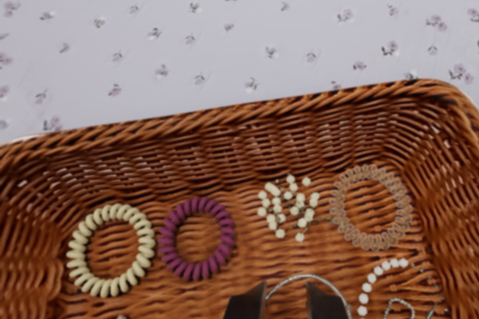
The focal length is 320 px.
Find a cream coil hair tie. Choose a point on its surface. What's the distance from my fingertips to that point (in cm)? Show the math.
Where the fingertips would meet: pixel (285, 285), depth ~ 16.2 cm
Cream coil hair tie: pixel (147, 264), depth ~ 20.1 cm
Forward = object depth - fingertip depth = 20.1 - 16.2 = 3.9 cm
Right of the fingertips ~ -8.6 cm
Down from the fingertips ~ 0.5 cm
Distance = sqrt(forward**2 + right**2 + down**2) = sqrt(3.9**2 + (-8.6)**2 + 0.5**2) = 9.5 cm
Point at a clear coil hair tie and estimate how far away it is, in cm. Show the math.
Position in the image: (396, 182)
Edges: (363, 165), (378, 250)
Span in pixels = sqrt((378 - 363)**2 + (250 - 165)**2) = 86 px
Real span ~ 5.5 cm
Distance = focal length * real span / span in pixels = 320 * 5.5 / 86 = 20.5 cm
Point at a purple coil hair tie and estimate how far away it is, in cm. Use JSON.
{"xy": [209, 203], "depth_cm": 21.3}
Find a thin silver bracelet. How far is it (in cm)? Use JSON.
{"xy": [348, 306], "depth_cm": 19.2}
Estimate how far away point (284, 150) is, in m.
0.21
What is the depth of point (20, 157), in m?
0.18
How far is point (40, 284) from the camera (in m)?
0.19
